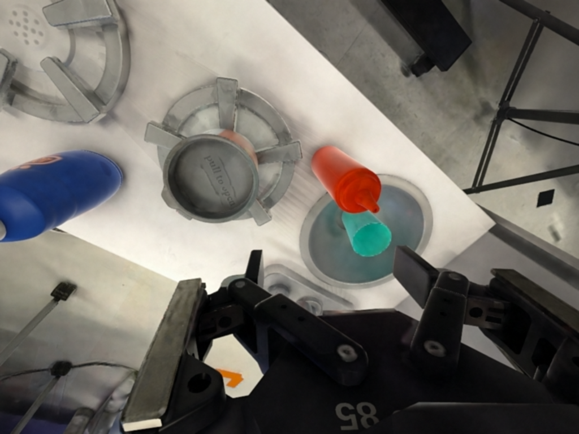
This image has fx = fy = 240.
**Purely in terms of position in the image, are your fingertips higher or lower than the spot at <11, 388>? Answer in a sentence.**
In the image, the fingertips appear higher than the spot at <11, 388>.

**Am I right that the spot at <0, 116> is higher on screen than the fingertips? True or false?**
True.

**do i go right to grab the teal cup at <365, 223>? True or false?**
true

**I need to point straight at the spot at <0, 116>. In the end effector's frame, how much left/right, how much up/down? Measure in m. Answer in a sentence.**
To center the spot at <0, 116> on the tool axis, the gripper moves 0.278 m to the left and 0.096 m up.

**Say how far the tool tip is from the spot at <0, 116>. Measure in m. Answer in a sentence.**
The straight-line distance between the gripper tips and the spot at <0, 116> is 0.307 m.

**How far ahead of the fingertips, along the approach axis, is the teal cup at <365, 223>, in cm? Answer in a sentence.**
Moving straight along its axis, the tool tip reaches the level of the teal cup at <365, 223> after 11.5 cm.

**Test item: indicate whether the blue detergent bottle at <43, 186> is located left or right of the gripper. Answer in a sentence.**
To line up with the blue detergent bottle at <43, 186>, the gripper must shift left.

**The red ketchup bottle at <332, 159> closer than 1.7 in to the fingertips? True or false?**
false

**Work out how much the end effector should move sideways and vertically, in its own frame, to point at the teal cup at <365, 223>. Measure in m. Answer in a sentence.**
To line the gripper up with the teal cup at <365, 223> in its own frame, it should move 0.069 m to the right and 0.019 m down.

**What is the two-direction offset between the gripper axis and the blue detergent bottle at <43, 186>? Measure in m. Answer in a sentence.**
The alignment correction needed for the blue detergent bottle at <43, 186> in gripper coordinates is 0.196 m to the left and 0.044 m up.

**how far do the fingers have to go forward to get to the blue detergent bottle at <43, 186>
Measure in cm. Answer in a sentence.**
Depth-wise, along the approach, the blue detergent bottle at <43, 186> lies in front of the fingers by 1.9 cm.

